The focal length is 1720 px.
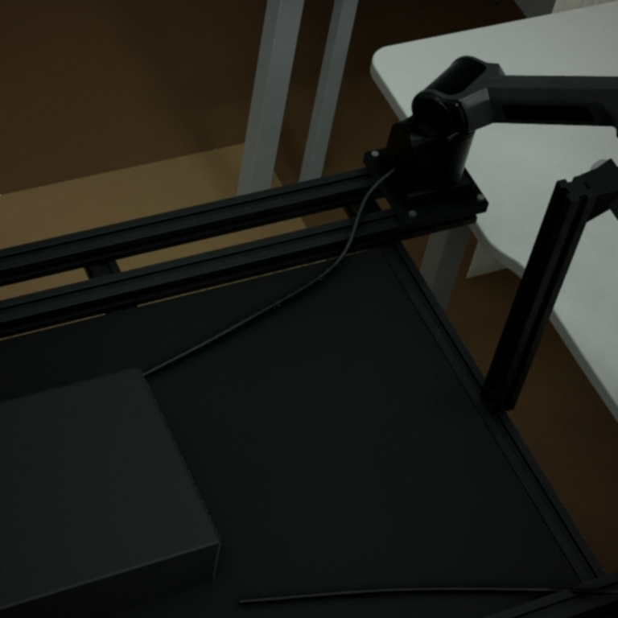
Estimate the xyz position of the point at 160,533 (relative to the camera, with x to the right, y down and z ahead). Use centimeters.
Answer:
(-14.5, 21.9, 167.7)

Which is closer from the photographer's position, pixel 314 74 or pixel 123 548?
pixel 123 548

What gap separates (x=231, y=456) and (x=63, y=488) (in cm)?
21.1

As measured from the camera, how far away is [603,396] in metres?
2.150

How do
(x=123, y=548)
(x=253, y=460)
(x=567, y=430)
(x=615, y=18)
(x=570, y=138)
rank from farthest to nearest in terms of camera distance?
1. (x=567, y=430)
2. (x=615, y=18)
3. (x=570, y=138)
4. (x=253, y=460)
5. (x=123, y=548)

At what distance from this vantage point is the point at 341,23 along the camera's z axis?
2.994 meters

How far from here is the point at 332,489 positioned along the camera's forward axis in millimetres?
1824

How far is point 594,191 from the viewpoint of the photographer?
1681mm

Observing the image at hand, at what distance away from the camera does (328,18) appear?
3668 mm

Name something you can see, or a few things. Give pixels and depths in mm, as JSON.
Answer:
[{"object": "black wire", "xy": [285, 299], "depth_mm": 1971}]

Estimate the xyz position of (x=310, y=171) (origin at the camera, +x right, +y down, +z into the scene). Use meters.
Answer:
(0.002, -0.261, 3.270)

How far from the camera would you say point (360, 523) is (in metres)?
1.801

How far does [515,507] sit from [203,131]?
1703mm

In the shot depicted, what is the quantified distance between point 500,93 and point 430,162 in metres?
0.136

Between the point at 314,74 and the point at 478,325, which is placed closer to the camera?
the point at 478,325

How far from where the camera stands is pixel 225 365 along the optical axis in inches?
75.23

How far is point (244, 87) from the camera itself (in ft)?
11.456

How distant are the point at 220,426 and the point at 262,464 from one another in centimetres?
6.5
